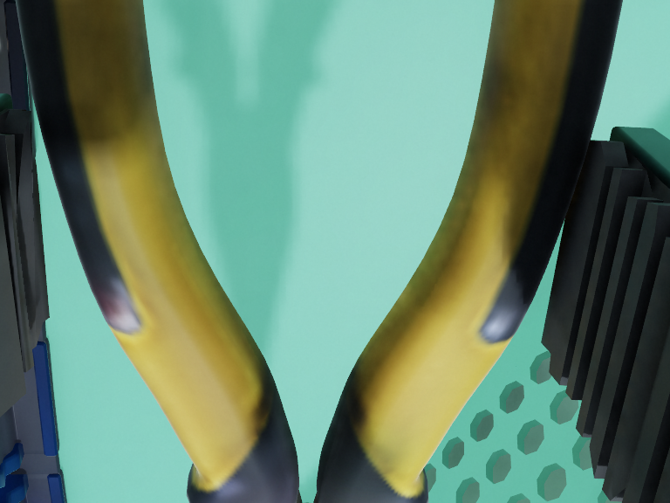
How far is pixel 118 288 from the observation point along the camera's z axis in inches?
3.15

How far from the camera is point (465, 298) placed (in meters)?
0.081

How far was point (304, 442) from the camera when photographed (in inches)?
8.42

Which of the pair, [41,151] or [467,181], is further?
[41,151]

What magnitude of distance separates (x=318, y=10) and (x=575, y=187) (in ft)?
0.330

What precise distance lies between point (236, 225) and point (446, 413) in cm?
10.6

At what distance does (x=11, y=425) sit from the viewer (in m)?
0.207

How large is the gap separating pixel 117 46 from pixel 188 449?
0.150 feet

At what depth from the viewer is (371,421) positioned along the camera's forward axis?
0.089 metres

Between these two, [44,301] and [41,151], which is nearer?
[44,301]

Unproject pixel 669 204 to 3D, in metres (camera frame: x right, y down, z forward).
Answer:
(0.024, -0.003, 0.059)

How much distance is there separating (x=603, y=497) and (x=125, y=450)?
125mm

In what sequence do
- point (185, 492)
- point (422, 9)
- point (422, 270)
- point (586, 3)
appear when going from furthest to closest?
point (185, 492) > point (422, 9) > point (422, 270) > point (586, 3)

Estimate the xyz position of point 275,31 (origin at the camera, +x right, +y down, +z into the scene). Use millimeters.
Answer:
(-12, -46, 166)

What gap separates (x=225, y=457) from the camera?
0.090 m

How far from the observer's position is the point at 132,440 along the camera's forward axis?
0.215m

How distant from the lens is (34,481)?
217 millimetres
